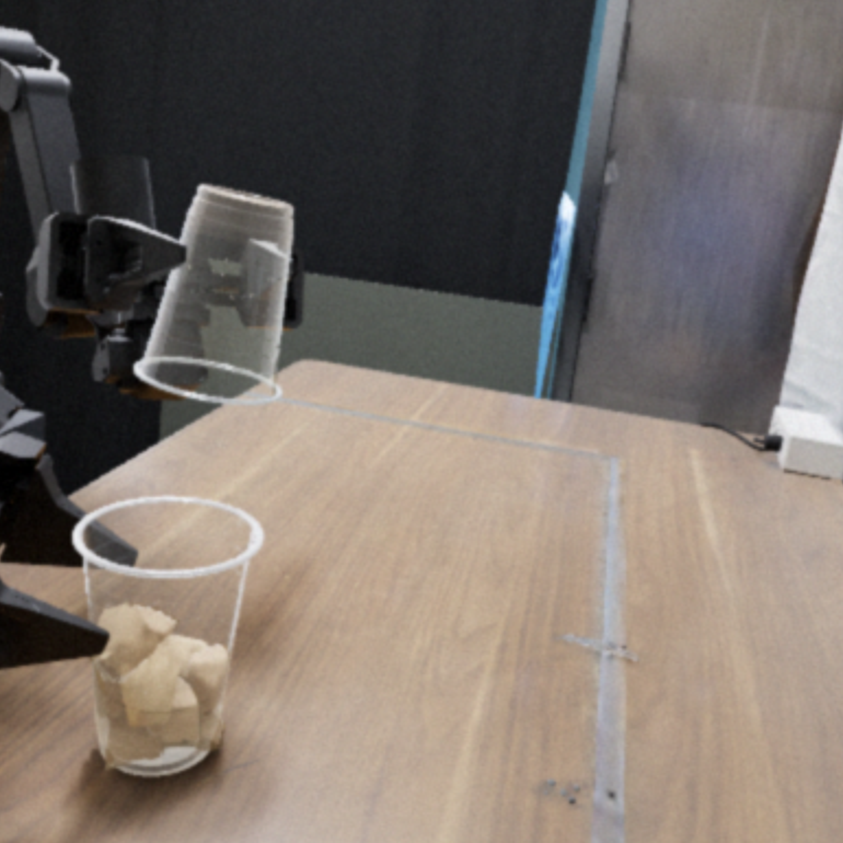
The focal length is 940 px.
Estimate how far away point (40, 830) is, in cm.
44.4
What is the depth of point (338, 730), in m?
0.544
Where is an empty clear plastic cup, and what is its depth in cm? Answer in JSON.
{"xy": [200, 338], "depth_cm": 56.8}
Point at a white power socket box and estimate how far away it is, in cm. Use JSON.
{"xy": [802, 454], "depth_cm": 111.7}
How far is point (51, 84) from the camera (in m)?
0.791
